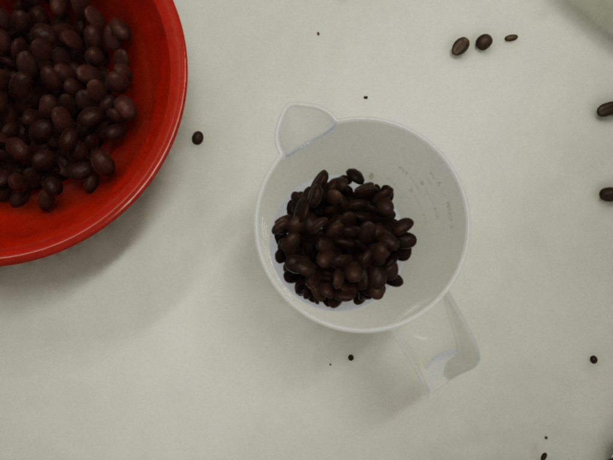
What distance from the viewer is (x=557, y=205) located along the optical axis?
0.370 meters

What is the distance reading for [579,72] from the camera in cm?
37.9

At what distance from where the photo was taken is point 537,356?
360 mm

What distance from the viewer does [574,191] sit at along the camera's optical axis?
0.371 metres

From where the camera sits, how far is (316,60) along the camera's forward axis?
0.368 metres

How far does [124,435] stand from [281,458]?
74 mm

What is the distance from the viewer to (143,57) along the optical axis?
33.8cm

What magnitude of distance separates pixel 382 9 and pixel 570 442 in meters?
0.238

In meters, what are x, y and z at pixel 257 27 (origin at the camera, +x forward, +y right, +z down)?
(0.367, -0.025, -0.103)

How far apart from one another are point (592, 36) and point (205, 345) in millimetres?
257

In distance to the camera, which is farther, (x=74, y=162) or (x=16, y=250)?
(x=74, y=162)

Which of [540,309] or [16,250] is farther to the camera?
[540,309]

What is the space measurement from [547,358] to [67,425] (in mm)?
234

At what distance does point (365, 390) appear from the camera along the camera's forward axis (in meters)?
0.350

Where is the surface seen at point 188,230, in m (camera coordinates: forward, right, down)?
(0.352, -0.058, 0.000)

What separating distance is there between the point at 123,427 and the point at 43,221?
0.337 ft

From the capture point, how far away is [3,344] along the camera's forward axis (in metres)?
0.339

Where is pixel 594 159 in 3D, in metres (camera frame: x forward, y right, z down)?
(0.374, 0.149, -0.036)

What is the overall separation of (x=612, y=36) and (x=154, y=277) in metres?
0.265

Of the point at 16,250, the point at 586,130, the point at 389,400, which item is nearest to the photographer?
the point at 16,250

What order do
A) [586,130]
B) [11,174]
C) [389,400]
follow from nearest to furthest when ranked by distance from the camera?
1. [11,174]
2. [389,400]
3. [586,130]

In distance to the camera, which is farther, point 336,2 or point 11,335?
point 336,2

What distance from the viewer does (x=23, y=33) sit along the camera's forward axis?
1.104 ft
